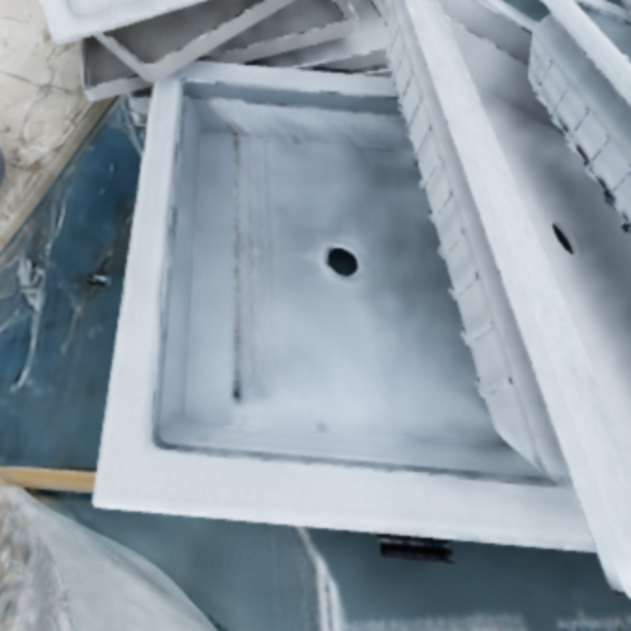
1. Range to the point at <480, 566> (cm)? Just the number.
17.0
2. Please report the distance between the lens and the point at <512, 23>. [cm] Just the number.
15.0
3. Give the depth of the point at <555, 409> relative to the camera. [cm] Just the number.
8.4
4. Okay, how far behind the point at <583, 73> does the point at <215, 107> sit (cm)? Just the number.
3.2
5. What's the range from the camera to the point at <383, 572> (cm)? Just the number.
16.6
